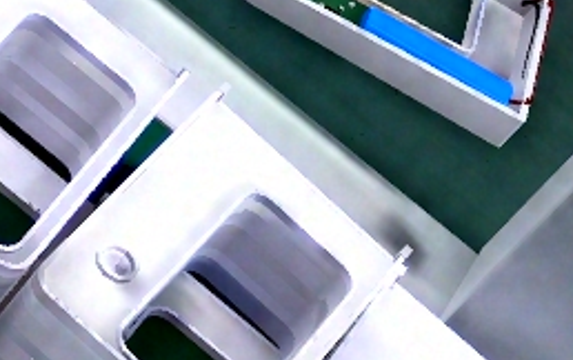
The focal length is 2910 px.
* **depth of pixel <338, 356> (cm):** 78.0
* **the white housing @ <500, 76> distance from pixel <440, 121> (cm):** 3.4
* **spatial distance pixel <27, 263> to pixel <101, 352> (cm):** 2.8
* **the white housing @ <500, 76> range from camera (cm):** 90.8
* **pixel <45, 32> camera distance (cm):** 75.7
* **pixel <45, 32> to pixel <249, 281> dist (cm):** 8.6
